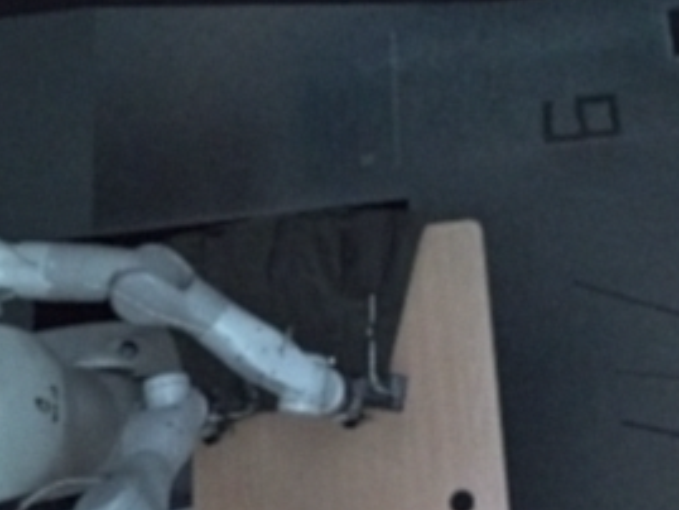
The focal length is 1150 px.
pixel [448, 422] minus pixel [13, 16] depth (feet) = -3.7
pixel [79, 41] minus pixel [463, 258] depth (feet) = 3.4
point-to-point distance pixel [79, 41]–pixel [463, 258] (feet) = 5.1
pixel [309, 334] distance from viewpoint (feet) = 7.6
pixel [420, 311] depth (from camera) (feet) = 7.5
